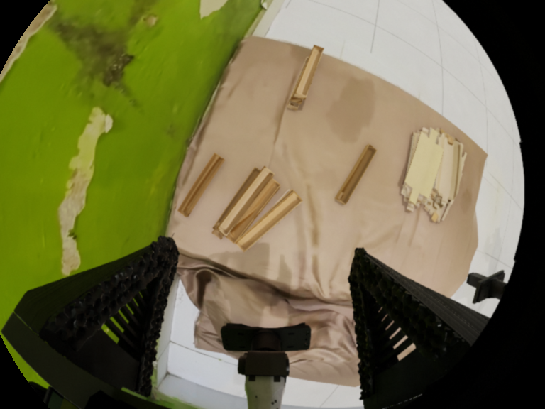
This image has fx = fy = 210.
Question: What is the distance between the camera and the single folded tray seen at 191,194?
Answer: 391 mm

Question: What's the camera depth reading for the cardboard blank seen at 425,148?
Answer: 366 mm

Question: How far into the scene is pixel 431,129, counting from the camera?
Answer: 393 mm

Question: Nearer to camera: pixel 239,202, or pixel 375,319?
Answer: pixel 375,319

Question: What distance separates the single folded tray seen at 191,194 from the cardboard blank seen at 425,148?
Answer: 513 mm

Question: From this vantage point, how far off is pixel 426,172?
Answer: 369 mm

